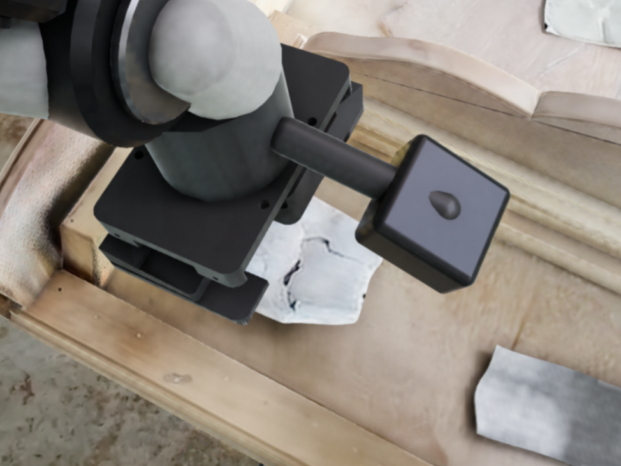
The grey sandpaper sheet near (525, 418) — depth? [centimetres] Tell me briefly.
Around 34.7 cm.
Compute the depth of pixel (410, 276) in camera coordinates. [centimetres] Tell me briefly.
Roughly 37.7 cm.
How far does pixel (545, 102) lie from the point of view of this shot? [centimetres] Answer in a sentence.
Its depth is about 32.1 cm.
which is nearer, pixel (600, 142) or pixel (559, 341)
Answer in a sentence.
Pixel (600, 142) is closest.
